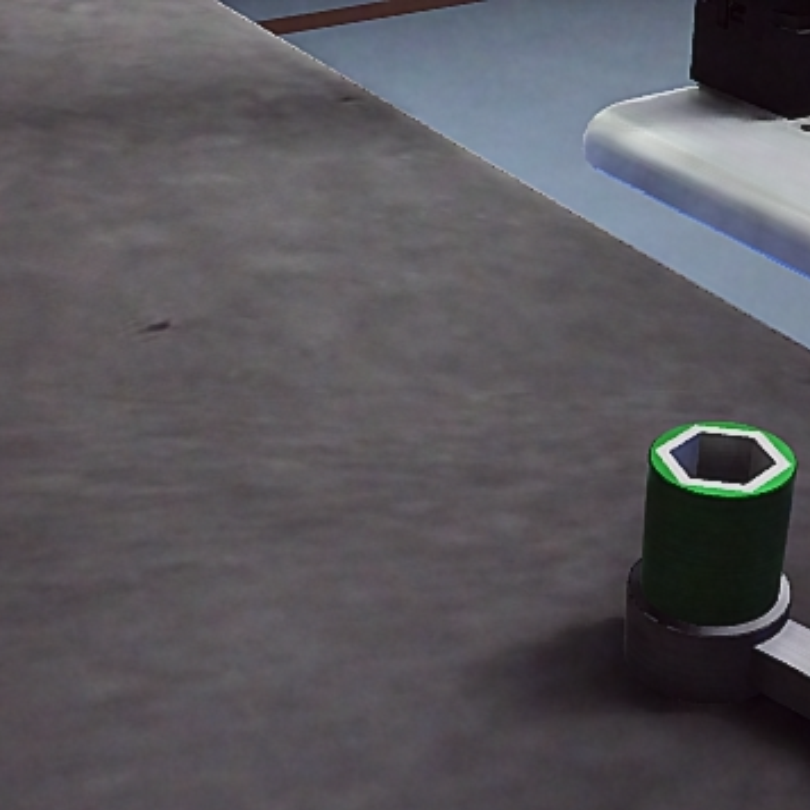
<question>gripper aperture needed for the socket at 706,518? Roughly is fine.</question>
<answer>2 centimetres</answer>
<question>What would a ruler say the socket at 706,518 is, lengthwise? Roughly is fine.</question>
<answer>3 centimetres</answer>
